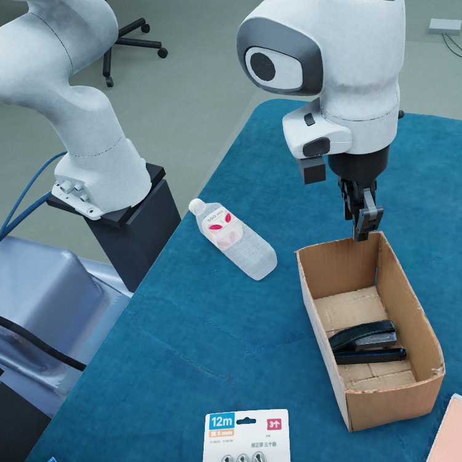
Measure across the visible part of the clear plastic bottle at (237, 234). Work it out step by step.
True size ≈ 7.0 cm
Edges: (222, 252), (246, 224)
Apparent size = √((246 − 222)² + (252 − 224)²) = 37 px
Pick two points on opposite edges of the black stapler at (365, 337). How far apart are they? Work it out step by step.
True size ≈ 5.9 cm
Edges: (364, 323), (369, 363)
Apparent size = √((369 − 364)² + (363 − 323)²) = 40 px
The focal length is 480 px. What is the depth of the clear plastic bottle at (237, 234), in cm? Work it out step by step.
Distance from the camera = focal length × true size ÷ apparent size = 480 × 7.0 ÷ 37 = 90.8 cm
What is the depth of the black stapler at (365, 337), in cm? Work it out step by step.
Distance from the camera = focal length × true size ÷ apparent size = 480 × 5.9 ÷ 40 = 70.8 cm
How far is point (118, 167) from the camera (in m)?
0.940
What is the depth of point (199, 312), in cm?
83.2
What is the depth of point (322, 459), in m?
0.657
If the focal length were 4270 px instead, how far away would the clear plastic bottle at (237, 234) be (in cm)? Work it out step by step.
Distance from the camera = focal length × true size ÷ apparent size = 4270 × 7.0 ÷ 37 = 807.8 cm
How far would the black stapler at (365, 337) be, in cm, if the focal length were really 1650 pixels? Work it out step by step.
Distance from the camera = focal length × true size ÷ apparent size = 1650 × 5.9 ÷ 40 = 243.4 cm
